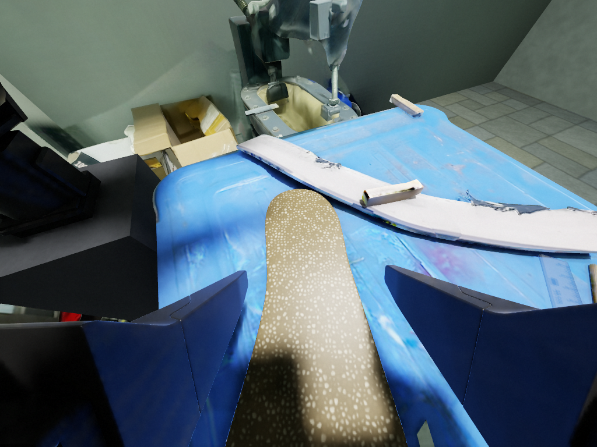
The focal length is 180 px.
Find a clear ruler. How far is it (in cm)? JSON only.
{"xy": [561, 297], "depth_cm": 13.5}
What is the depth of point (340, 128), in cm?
25.9
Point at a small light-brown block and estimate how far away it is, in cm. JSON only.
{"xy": [406, 105], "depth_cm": 27.5}
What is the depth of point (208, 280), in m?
0.151
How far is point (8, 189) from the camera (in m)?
0.149
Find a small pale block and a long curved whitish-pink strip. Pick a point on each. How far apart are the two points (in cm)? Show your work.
Small pale block: at (404, 194), depth ≈ 17.0 cm
Long curved whitish-pink strip: at (554, 234), depth ≈ 15.3 cm
Gap across the image ≈ 12.1 cm
Depth gap = 17.0 - 15.3 = 1.7 cm
Straight-line distance = √(gap across the image² + depth gap²) = √(12.1² + 1.7²) = 12.2 cm
